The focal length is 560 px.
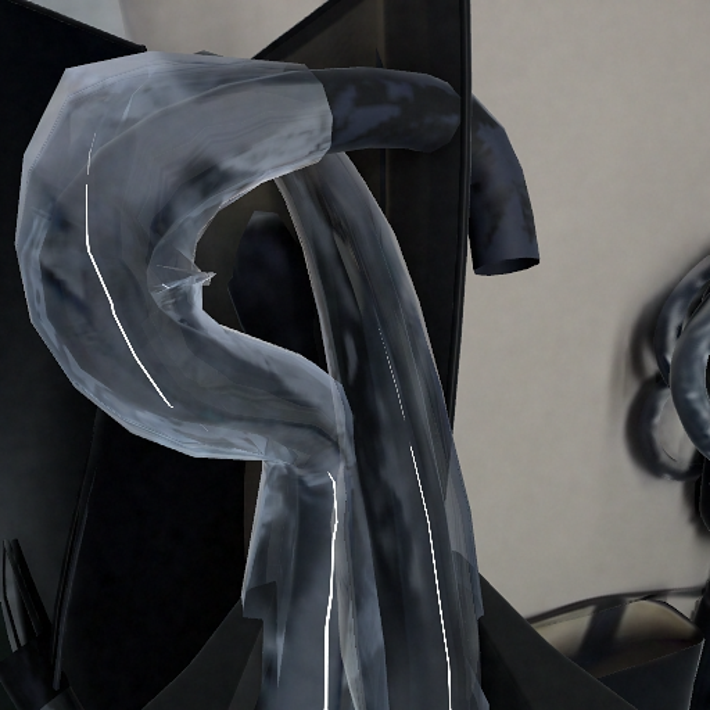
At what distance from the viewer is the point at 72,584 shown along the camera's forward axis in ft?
0.447

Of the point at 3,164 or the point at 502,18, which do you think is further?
the point at 502,18

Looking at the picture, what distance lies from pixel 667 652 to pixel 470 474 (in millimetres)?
295

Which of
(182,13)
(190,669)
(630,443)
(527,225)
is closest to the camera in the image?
(190,669)

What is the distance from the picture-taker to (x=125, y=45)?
14.7 centimetres

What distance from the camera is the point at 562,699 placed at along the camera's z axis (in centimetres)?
5.9

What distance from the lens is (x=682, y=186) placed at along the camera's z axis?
357mm

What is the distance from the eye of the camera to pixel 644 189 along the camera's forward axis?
0.351 meters

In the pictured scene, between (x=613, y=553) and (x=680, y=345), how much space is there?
0.731 ft

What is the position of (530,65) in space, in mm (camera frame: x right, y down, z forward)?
(96, -158, 305)

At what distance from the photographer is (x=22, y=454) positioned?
17.4cm

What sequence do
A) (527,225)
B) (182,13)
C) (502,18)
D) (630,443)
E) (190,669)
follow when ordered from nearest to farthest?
(190,669), (527,225), (182,13), (502,18), (630,443)

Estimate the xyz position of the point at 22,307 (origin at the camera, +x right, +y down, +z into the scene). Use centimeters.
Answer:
(-10.7, -1.5, 18.0)

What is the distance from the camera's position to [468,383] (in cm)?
37.4

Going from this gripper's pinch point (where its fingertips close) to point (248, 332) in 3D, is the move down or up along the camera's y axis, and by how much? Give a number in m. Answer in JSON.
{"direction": "up", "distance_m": 0.049}

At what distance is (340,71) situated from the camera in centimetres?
8.1

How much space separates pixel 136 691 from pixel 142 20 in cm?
26.7

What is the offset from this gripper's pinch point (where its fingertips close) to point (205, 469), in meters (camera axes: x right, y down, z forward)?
(-0.038, -0.016, 0.031)

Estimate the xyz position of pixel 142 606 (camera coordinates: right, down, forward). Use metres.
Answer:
(-0.051, 0.060, 0.133)

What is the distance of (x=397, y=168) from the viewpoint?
0.334ft

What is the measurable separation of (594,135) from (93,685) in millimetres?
352

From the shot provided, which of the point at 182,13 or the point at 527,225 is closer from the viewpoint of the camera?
the point at 527,225

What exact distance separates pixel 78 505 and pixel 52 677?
42 mm

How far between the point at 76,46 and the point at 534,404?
338 mm

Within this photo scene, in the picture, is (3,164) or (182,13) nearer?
(3,164)

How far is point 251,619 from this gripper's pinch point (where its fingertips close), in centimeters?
2.9

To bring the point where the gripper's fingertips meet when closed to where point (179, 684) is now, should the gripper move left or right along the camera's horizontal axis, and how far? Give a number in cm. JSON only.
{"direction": "left", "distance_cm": 2.2}
